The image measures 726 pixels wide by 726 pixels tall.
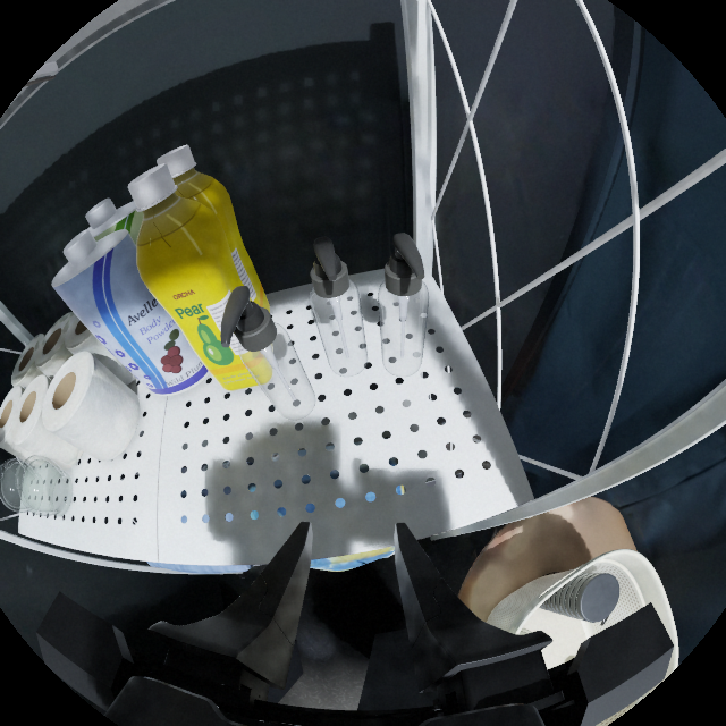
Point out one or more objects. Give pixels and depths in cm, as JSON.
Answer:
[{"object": "paper roll", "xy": [82, 403], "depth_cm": 20.3}, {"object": "pump bottle", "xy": [397, 309], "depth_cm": 21.3}, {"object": "clear round container", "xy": [48, 491], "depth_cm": 18.7}]

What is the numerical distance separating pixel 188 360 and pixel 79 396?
0.422 ft

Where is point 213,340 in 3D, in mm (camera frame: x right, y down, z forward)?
(-124, -18, 230)

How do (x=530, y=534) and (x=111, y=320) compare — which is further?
(x=530, y=534)

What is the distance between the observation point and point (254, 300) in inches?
11.40

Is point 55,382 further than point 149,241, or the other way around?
point 55,382

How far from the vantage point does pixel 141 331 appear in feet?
0.717

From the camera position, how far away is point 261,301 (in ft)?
1.021

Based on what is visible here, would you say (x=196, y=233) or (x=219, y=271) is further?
(x=219, y=271)

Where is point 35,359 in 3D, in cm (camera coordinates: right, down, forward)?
(-47.3, -0.6, 25.0)

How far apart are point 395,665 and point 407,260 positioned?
796 mm

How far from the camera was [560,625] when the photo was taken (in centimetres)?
32.8

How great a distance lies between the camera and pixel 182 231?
0.154m

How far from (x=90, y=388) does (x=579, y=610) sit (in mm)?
654

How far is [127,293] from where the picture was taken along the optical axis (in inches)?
7.41

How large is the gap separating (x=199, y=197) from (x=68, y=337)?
0.269 metres

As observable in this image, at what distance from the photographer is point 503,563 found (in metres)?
0.433

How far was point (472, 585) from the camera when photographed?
1.372 feet
